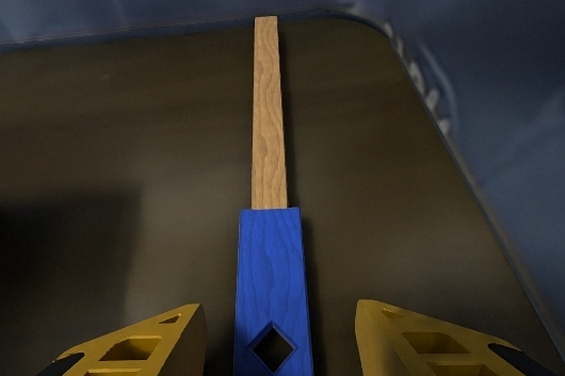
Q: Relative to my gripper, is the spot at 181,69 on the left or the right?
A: left
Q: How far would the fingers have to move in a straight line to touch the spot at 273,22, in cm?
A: 19.5 cm
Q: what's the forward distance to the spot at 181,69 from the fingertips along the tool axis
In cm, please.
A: 15.2 cm
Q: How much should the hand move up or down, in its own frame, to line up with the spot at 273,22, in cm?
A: up: 9.7 cm
